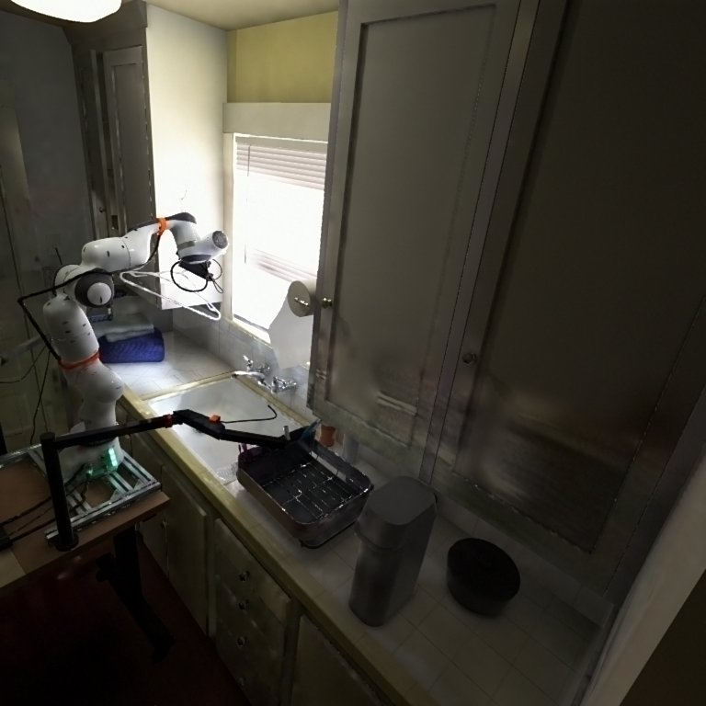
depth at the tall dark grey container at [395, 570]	1038 mm.
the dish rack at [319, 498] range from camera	1425 mm.
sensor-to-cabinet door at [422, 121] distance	910 mm.
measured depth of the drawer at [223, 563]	1493 mm.
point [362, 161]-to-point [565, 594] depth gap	203 mm.
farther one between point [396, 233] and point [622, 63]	Point [396, 233].
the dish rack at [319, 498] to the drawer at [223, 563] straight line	429 mm.
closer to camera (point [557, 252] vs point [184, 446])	Point [557, 252].
